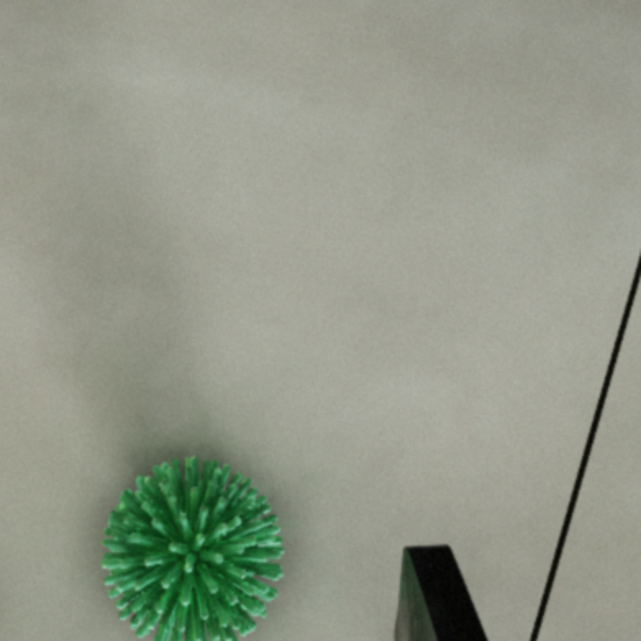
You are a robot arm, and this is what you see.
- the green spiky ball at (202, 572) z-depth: 175 millimeters
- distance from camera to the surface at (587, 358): 220 millimeters
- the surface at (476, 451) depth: 216 millimeters
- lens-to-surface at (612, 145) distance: 221 millimeters
